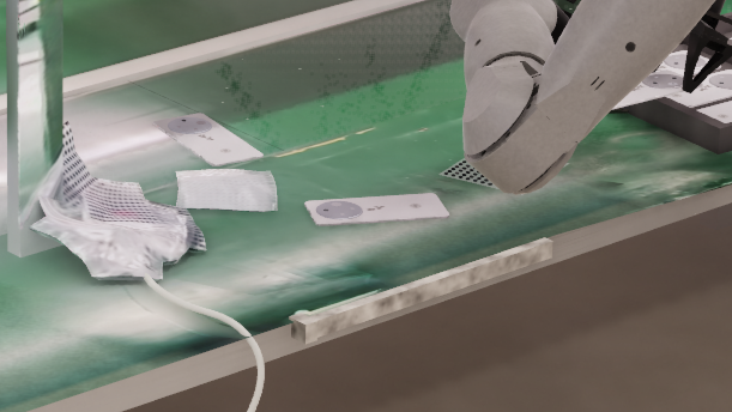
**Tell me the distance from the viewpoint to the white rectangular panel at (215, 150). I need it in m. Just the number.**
4.52

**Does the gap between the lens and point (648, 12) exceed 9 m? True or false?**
false

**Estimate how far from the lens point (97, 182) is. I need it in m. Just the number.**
4.32

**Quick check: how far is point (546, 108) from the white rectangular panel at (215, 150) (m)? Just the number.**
0.73

